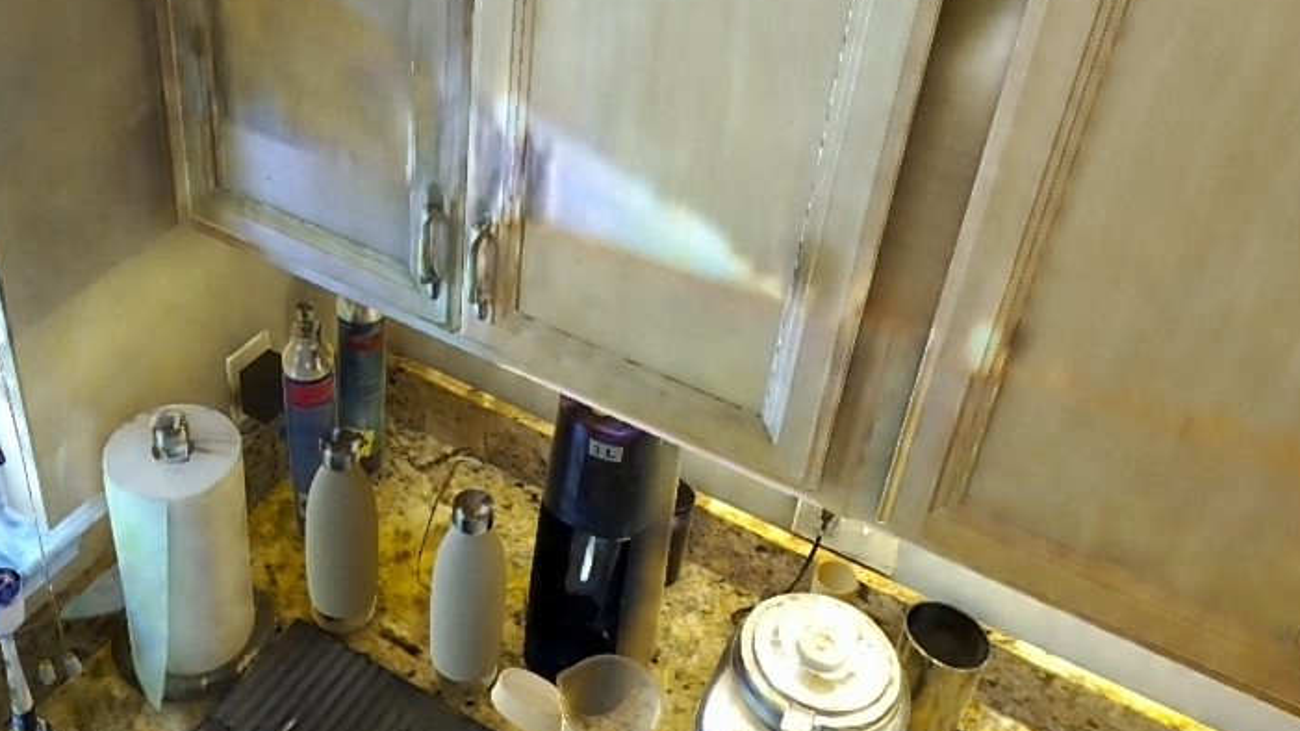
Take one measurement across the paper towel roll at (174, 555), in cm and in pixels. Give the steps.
True size ≈ 13.5 cm
Endpoints: (118, 565), (248, 544)
Size in the image = √((248 - 118)² + (565 - 544)²) = 132 px
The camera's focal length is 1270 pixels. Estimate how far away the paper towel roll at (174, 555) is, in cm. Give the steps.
Distance from the camera = focal length × true size / size in the image = 1270 × 13.5 / 132 = 129.9 cm
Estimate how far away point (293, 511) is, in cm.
166.2
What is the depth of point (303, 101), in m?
1.18
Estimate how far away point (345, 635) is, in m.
1.51
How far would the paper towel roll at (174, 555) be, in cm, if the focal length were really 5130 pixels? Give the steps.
Distance from the camera = focal length × true size / size in the image = 5130 × 13.5 / 132 = 524.7 cm
